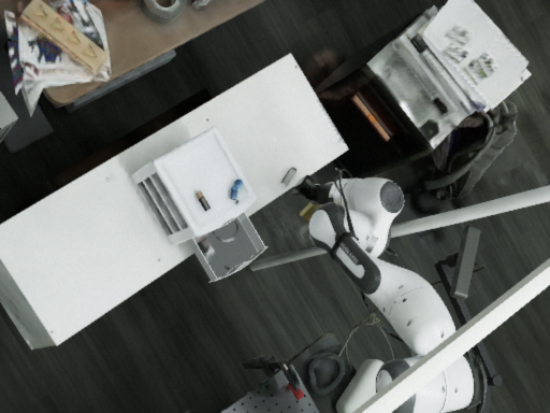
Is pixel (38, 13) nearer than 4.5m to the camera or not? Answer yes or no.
Yes

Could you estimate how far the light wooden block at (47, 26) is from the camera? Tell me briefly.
That's 2.29m.

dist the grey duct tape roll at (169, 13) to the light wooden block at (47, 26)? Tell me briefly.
roughly 0.31m

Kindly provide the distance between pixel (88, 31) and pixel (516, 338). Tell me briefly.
approx 2.13m

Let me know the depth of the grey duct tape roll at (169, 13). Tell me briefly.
2.43m, roughly.

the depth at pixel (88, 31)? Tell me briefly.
That's 2.38m.

